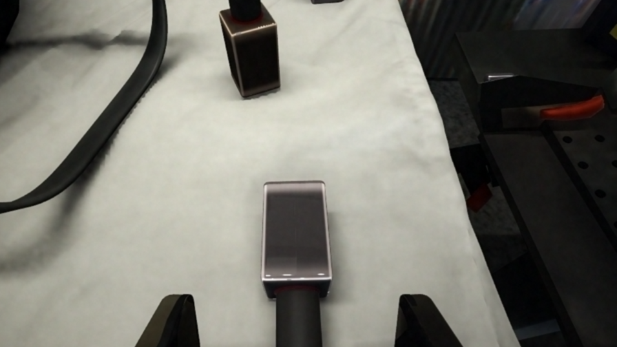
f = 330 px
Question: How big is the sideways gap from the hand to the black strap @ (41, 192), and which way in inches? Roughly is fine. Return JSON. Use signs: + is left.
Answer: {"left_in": 5}

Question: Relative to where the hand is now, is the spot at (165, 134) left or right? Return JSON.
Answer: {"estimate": "left"}

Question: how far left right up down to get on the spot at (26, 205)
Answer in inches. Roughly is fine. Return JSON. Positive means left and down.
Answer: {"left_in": 4, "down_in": 0}

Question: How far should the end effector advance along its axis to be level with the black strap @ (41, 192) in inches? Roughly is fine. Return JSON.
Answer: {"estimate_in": 3}

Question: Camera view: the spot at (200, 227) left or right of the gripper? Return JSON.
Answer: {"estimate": "left"}

